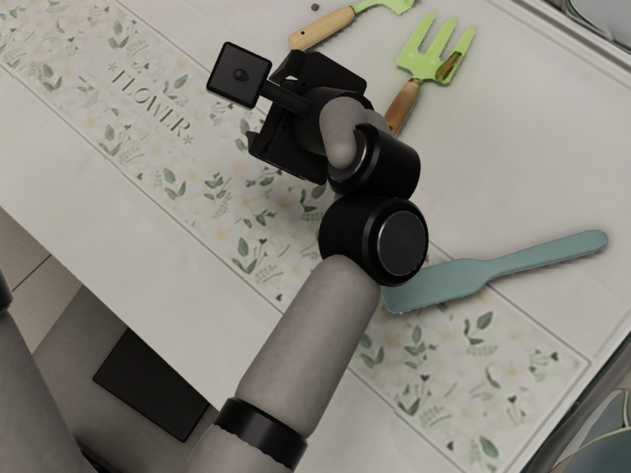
Operator: What distance is the green hand rake at (x=338, y=18) from the camera at?
Robot: 0.901 meters
Operator: Estimate the distance from the camera to the green hand fork at (x=422, y=69).
Robot: 0.878 meters
Operator: What is the true 3D distance from the grey blue scrubbing brush at (x=451, y=279) to the green hand rake at (x=338, y=18)?
Robot: 0.331 meters
Operator: Check if the grey blue scrubbing brush at (x=451, y=279) is closer to camera than point (x=89, y=417). True or false?
Robot: true
